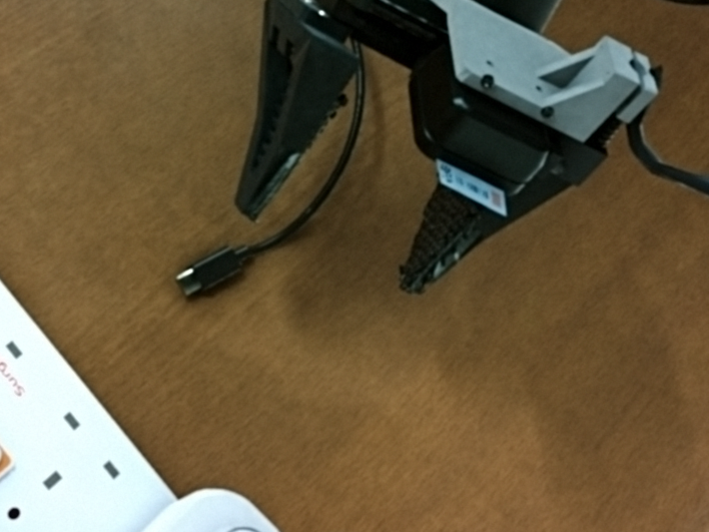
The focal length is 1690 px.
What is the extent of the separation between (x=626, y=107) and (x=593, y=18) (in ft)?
1.022

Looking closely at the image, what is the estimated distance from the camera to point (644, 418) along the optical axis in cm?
77.5

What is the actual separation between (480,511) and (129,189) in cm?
19.7

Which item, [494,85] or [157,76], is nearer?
[494,85]

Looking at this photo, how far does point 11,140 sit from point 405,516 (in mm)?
217

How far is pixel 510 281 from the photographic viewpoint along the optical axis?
76.0 centimetres

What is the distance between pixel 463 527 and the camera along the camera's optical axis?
0.700 meters

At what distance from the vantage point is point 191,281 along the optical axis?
66.4 cm

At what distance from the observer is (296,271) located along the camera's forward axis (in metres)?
0.699

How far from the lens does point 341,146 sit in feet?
2.411

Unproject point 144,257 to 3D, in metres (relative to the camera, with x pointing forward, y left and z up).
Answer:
(0.662, 0.082, 0.003)

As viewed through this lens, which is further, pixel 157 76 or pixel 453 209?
pixel 157 76

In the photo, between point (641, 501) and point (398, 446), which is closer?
point (398, 446)

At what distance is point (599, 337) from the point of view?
777 mm

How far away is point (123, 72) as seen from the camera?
2.252 feet

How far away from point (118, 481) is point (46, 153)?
0.140m

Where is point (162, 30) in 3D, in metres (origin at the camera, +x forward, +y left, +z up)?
(0.704, 0.081, 0.099)
